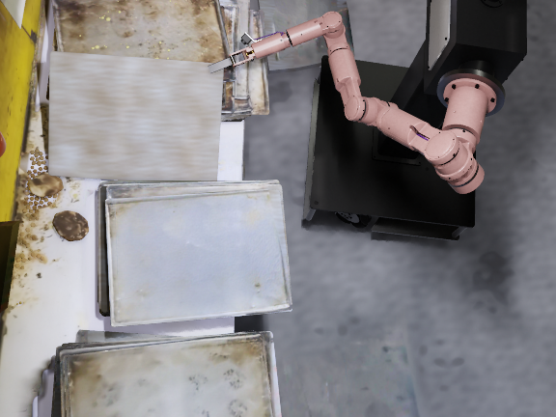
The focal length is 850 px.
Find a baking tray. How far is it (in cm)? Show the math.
Position in the image: (119, 128)
Opposite edges: (49, 113), (220, 123)
Apparent span = √((220 − 49)² + (123 − 113)²) = 171 px
True span ≈ 42.9 cm
Depth = focal length × true span ÷ apparent span = 850 × 42.9 ÷ 171 = 213.2 cm
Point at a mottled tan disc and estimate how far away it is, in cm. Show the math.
Position in the image: (49, 185)
Opposite edges: (30, 189), (60, 179)
Apparent span = √((60 − 30)² + (189 − 179)²) = 32 px
True span ≈ 7.8 cm
Depth = focal length × true span ÷ apparent span = 850 × 7.8 ÷ 32 = 207.2 cm
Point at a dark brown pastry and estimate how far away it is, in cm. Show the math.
Position in the image: (74, 231)
Opposite edges: (54, 225), (88, 225)
Apparent span = 88 − 54 = 34 px
True span ≈ 8.3 cm
Depth = focal length × true span ÷ apparent span = 850 × 8.3 ÷ 34 = 207.5 cm
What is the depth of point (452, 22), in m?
2.07
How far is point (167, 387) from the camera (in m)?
1.90
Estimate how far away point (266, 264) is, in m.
2.15
